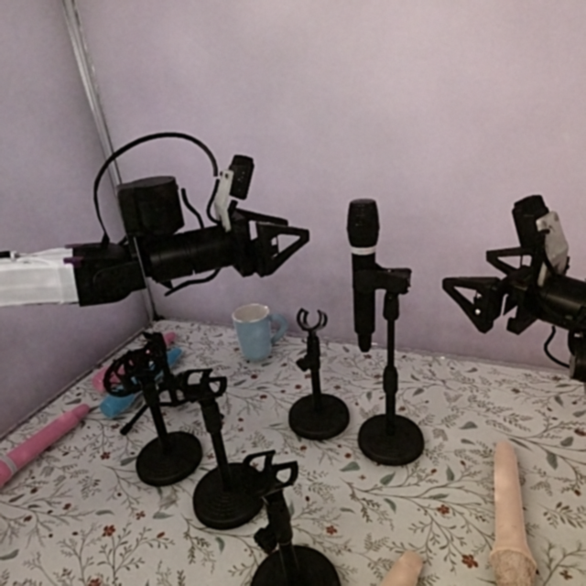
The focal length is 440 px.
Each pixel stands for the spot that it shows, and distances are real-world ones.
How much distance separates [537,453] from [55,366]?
3.272 feet

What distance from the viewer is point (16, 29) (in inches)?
34.29

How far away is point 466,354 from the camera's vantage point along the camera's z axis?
0.962 meters

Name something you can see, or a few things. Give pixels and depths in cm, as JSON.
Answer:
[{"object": "short black stand", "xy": [180, 461], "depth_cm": 73.4}, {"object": "pink microphone", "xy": [35, 442], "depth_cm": 79.2}, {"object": "black microphone", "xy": [362, 235], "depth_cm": 59.1}, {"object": "beige microphone", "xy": [509, 503], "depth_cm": 58.6}]

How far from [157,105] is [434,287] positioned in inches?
28.92

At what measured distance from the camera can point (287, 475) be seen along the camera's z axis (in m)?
0.711

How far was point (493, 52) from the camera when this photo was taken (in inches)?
27.68

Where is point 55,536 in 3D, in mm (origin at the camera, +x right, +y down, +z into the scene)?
(-353, 361, 652)

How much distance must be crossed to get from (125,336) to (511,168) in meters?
1.012

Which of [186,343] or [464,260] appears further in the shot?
[186,343]

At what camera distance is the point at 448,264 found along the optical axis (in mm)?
890

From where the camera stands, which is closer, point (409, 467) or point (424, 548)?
point (424, 548)

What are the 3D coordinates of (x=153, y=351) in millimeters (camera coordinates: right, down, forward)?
(-248, 103, 780)

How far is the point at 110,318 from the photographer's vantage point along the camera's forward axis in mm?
1158

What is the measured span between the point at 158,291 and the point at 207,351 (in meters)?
0.293

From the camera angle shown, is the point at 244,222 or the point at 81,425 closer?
the point at 244,222

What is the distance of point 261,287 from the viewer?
1105 mm

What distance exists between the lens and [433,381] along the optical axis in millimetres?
887
